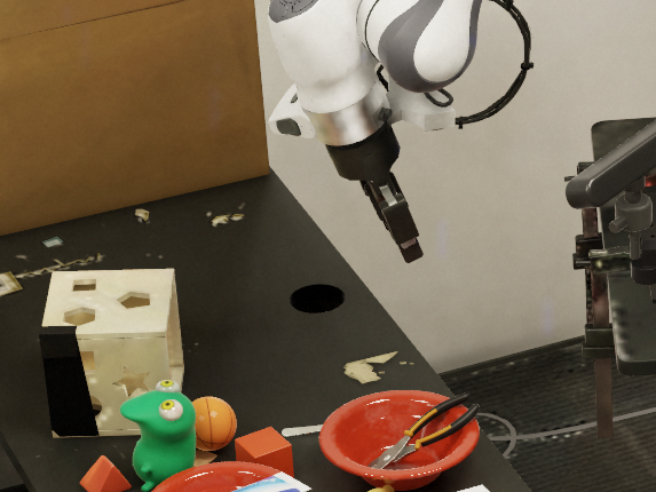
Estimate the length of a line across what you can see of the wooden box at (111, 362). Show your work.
Physical span ≈ 19.5 cm
Endpoints: (108, 270), (114, 435)
Apparent span = sqrt((114 - 108)^2 + (435 - 270)^2) = 165 px
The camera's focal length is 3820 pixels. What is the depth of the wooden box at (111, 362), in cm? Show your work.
Depth = focal length * physical span / apparent span = 3820 * 19.5 / 165 = 451.5 cm
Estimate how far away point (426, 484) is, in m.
4.290
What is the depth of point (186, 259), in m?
4.726
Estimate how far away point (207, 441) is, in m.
4.332
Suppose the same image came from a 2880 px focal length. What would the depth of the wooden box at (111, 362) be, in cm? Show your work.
Depth = focal length * physical span / apparent span = 2880 * 19.5 / 165 = 340.4 cm
